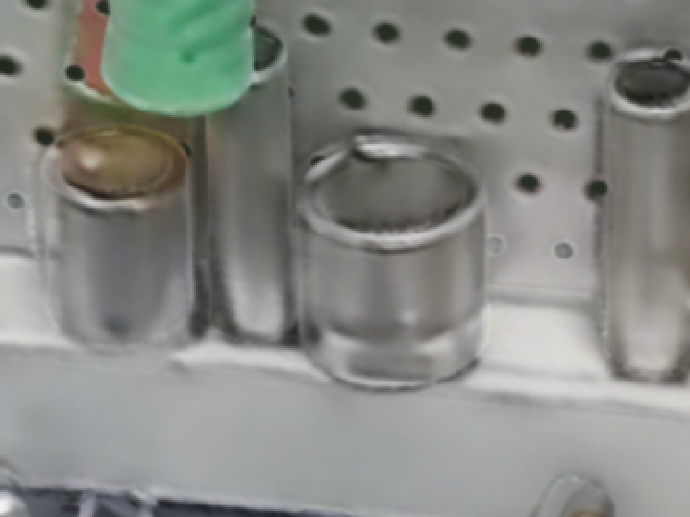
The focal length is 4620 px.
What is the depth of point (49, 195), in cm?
98.6
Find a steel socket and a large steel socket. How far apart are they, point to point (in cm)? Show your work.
Steel socket: pixel (112, 254), depth ≈ 98.6 cm
Large steel socket: pixel (419, 273), depth ≈ 97.2 cm
Gap across the image ≈ 6.6 cm
Depth gap = 98.6 − 97.2 = 1.4 cm
Distance = √(gap across the image² + depth gap²) = √(6.6² + 1.4²) = 6.7 cm
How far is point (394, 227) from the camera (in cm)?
100.7
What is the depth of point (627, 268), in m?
0.981
